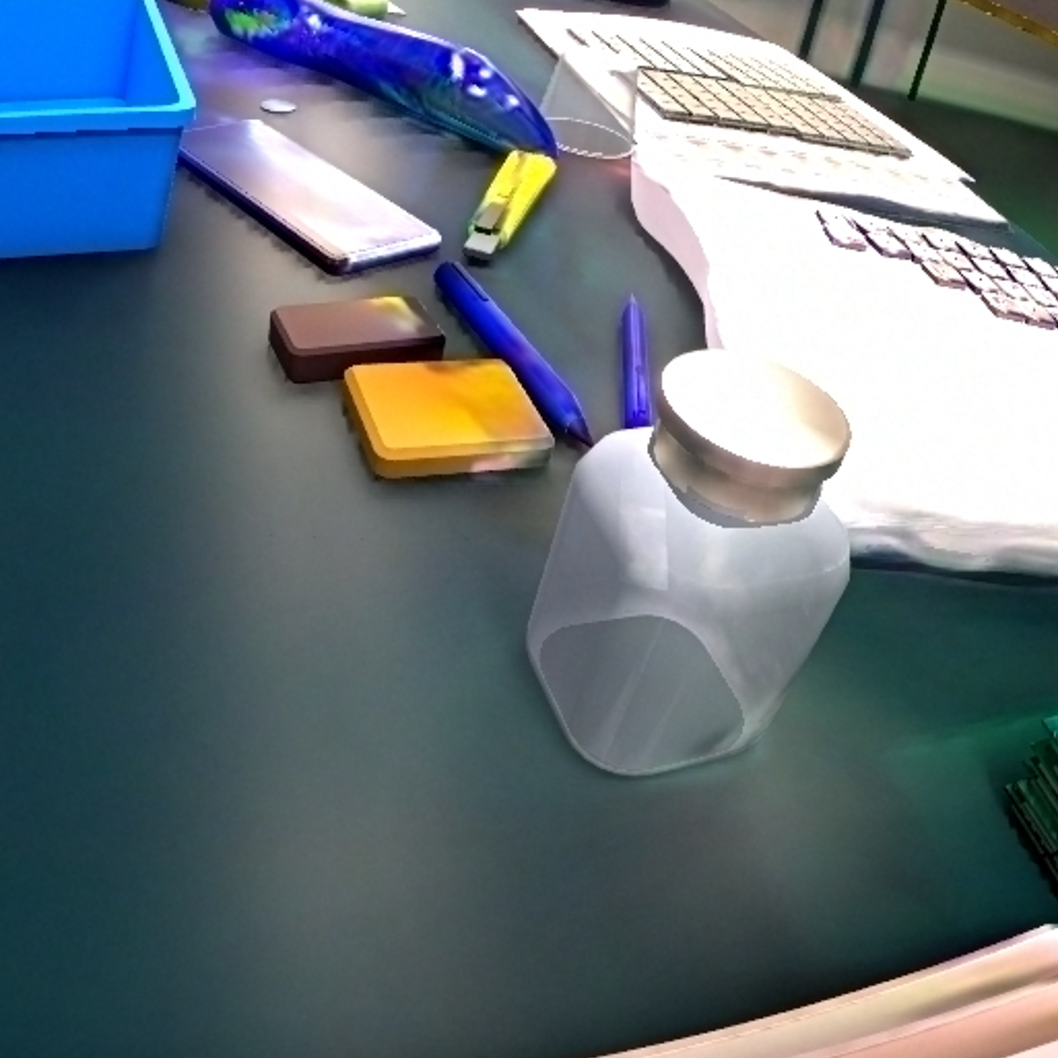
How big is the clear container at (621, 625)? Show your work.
Actual size ≈ 11.8 cm
Opposite edges: (637, 775), (761, 357)
Size in the image = √((761 - 637)² + (775 - 357)²) = 436 px
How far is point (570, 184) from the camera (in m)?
0.635
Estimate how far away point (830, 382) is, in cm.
41.5
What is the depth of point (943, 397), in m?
0.423
